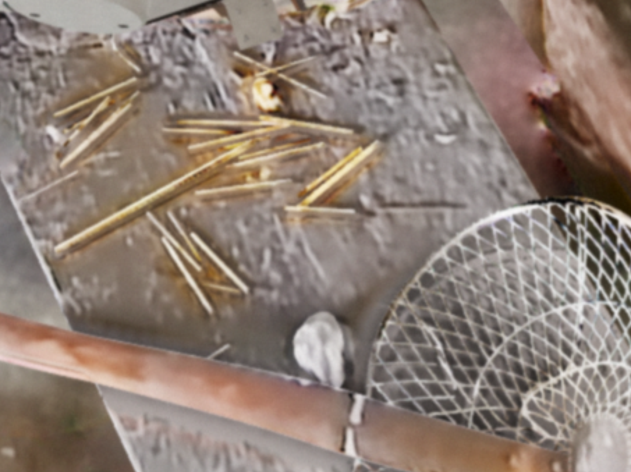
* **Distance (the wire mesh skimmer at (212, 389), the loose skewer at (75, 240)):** 17 cm
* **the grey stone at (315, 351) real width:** 4 cm
